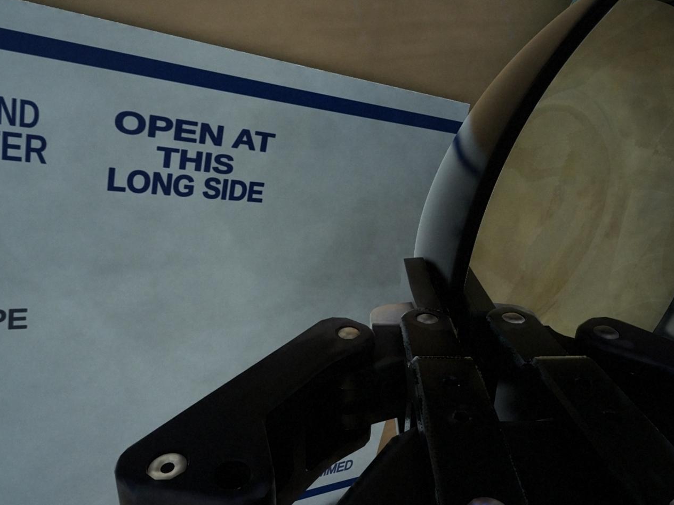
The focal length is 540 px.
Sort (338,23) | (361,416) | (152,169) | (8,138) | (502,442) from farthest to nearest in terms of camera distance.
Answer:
(338,23), (152,169), (8,138), (361,416), (502,442)

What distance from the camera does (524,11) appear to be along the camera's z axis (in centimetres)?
27.3

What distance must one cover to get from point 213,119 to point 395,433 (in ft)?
0.728

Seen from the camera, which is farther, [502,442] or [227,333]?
[227,333]

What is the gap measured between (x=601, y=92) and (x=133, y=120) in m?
0.182

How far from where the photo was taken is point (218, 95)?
0.667 ft

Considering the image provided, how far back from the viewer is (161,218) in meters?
0.208

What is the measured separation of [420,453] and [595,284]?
211 millimetres

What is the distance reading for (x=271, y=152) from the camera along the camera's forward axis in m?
0.222

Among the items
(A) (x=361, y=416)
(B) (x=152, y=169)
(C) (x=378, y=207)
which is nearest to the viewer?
(A) (x=361, y=416)

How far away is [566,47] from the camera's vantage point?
0.421 ft

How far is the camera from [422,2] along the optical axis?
240mm

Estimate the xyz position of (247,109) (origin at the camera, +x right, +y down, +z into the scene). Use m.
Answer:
(-0.035, -0.055, 0.211)

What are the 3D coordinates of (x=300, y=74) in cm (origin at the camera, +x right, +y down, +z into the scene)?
(-1.5, -7.1, 21.7)

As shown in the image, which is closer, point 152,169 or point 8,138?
point 8,138

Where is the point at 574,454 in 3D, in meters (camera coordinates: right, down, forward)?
(0.037, 0.032, 0.086)

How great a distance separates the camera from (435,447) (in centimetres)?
7.7

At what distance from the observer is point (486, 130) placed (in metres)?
0.140

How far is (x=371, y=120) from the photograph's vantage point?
0.789 ft

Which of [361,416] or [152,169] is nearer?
[361,416]

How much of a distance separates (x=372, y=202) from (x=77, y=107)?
0.425 feet

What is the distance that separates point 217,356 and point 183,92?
0.114 metres

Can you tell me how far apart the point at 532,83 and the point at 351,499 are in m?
0.102
